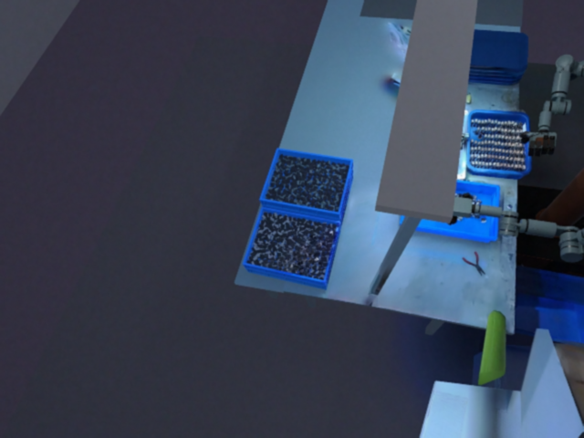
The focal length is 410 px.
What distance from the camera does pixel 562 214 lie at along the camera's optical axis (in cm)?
214.9

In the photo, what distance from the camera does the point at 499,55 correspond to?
2295 mm

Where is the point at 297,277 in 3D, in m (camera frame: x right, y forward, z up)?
(0.028, 1.892, -0.275)

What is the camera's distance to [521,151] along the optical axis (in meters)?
2.054

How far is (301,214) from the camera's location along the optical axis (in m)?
1.984

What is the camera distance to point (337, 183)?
6.564 feet

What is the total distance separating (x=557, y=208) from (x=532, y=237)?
0.246 meters

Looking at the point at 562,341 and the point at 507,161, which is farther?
the point at 507,161

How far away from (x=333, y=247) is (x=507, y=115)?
120.1cm

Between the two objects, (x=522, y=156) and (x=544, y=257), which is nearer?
(x=522, y=156)

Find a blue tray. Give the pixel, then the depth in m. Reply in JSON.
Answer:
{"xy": [516, 52], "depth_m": 2.288}

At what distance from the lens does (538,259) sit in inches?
90.79

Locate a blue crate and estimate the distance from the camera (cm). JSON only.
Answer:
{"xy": [324, 282], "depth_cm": 182.0}

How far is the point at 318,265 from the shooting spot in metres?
1.908

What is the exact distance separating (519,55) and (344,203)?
4.422ft

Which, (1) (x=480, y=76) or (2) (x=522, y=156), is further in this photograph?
(1) (x=480, y=76)

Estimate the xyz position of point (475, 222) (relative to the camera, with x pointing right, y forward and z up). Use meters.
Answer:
(0.895, 1.974, -0.016)

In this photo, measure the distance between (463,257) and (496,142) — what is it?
66.1 centimetres

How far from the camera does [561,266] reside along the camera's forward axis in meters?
2.317
